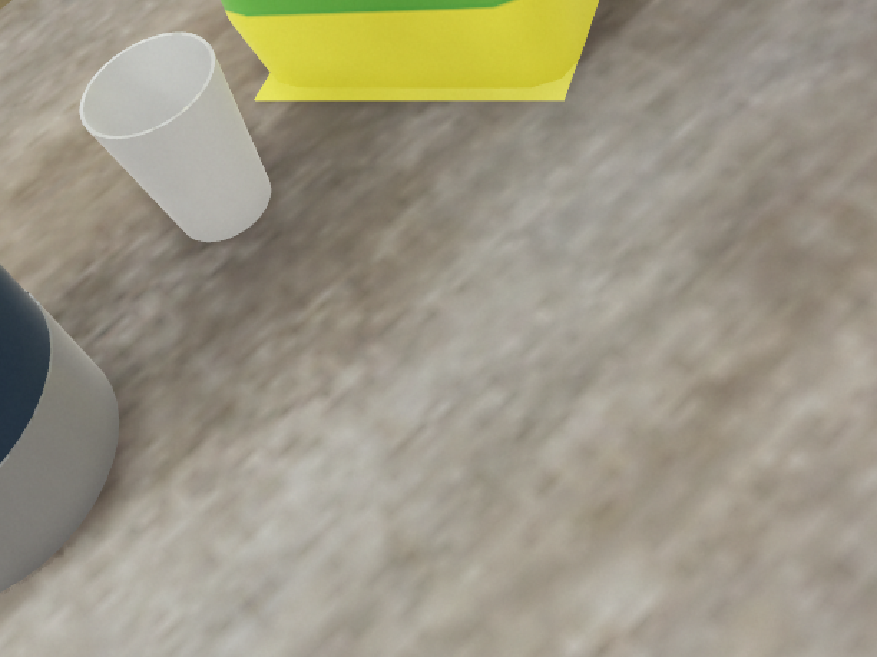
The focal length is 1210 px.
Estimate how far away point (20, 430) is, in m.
0.268
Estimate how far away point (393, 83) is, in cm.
35.0
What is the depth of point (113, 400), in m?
0.308
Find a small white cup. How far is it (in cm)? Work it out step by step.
Position in the image: (159, 113)
Edge pixels: (117, 54), (265, 209)
Size in the image = √((265 − 117)² + (209 − 54)²) = 214 px
Real size ≈ 5.7 cm
Depth = focal length × real size ÷ size in the image = 1210 × 5.7 ÷ 214 = 32.2 cm
